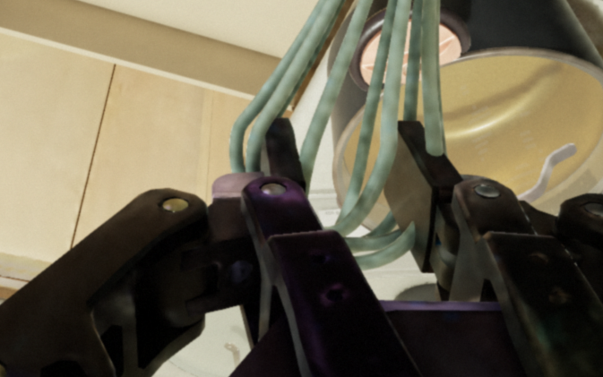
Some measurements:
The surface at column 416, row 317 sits 102 millimeters from the camera.
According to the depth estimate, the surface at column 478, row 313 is 104 millimeters from the camera.
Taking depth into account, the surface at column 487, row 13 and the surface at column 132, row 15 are 415 millimeters apart.
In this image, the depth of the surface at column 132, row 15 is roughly 741 millimeters.
